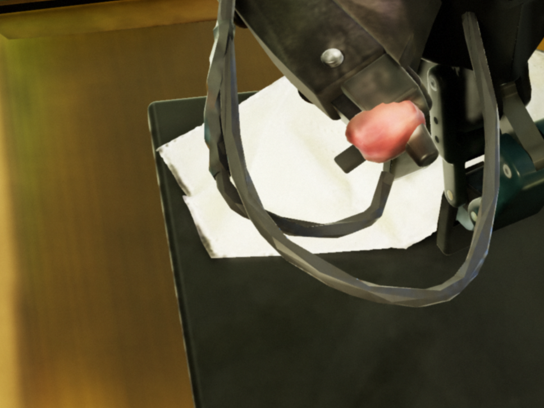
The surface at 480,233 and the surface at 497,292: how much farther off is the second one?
22.5 cm
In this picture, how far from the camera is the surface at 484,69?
70.9 cm
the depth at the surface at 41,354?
164.3 cm
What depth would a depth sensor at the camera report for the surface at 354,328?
85.7 cm
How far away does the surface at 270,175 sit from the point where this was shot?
89.8 cm
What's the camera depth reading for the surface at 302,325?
85.8 cm
